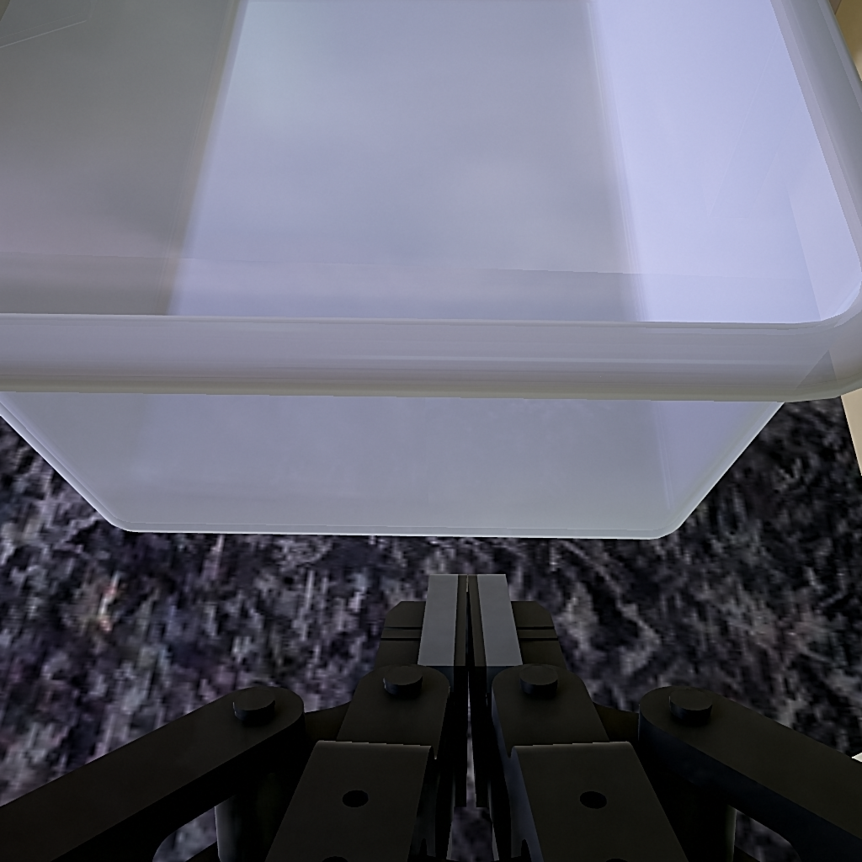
Aligning the TCP with pixel 13,617 requires a shift to the left.
The fingertips would draw level with pixel 13,617 after a forward move of 15.4 centimeters.
For the fingertips to be even with pixel 63,590, the arm must advance 16.2 centimeters.
